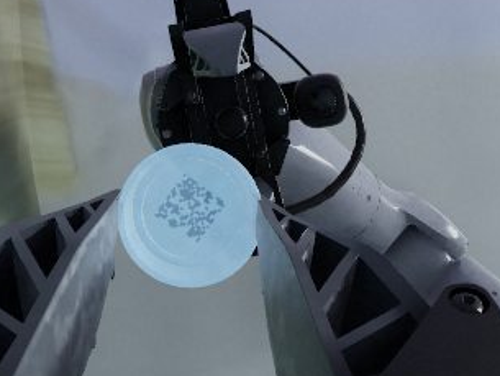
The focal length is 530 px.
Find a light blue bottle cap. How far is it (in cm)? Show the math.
Location: (184, 199)
Edges: (189, 143), (189, 287)
Size in pixels = 287 - 143 = 144 px
Real size ≈ 3.2 cm
Depth = focal length × real size / size in pixels = 530 × 3.2 / 144 = 11.8 cm
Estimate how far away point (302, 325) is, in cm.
7.3
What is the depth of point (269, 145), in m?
0.273
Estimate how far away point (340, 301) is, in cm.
8.0
